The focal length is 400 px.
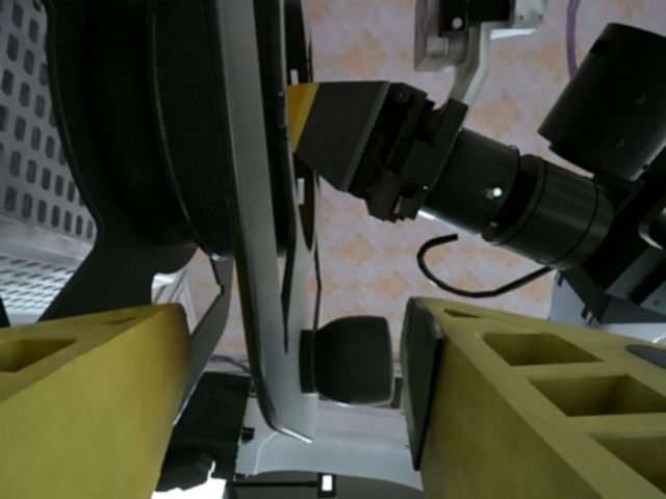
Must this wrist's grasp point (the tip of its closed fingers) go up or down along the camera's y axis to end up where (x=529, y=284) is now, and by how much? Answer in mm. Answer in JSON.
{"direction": "down", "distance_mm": 46}

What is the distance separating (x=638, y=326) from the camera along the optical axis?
0.842 feet

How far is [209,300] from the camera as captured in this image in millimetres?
707

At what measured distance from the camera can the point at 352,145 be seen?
208mm

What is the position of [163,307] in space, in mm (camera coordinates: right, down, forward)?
(-31, 10, 73)

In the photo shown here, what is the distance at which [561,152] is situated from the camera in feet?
0.715

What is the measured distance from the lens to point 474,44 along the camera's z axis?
0.701 ft

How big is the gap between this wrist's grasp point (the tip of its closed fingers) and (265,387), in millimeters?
13

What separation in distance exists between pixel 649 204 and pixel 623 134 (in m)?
0.052

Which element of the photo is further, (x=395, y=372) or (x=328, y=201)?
(x=395, y=372)

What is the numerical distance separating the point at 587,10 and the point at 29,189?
1.902ft

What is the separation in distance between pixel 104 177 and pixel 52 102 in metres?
0.027

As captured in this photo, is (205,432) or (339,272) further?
(339,272)

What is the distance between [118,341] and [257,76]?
5.2 centimetres

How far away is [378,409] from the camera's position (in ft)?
1.268

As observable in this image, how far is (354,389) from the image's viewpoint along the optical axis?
0.117 m

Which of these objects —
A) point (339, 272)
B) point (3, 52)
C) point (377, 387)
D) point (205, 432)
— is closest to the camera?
point (377, 387)

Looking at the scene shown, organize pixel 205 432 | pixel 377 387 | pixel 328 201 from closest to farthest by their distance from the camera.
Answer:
pixel 377 387 < pixel 205 432 < pixel 328 201

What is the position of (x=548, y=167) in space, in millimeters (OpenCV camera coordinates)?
(119, -45, 223)

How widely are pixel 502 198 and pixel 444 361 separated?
0.601 ft

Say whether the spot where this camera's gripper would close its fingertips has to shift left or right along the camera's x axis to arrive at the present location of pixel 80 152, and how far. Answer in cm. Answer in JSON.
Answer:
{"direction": "left", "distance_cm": 7.0}

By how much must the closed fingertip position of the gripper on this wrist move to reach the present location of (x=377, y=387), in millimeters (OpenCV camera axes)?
(20, 26, 38)

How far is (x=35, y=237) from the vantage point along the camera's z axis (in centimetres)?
18.4

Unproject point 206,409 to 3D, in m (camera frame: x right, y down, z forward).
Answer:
(-0.108, 0.137, 0.345)

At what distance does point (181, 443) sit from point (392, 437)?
18.1cm

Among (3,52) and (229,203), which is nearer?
(229,203)

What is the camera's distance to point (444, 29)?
0.655ft
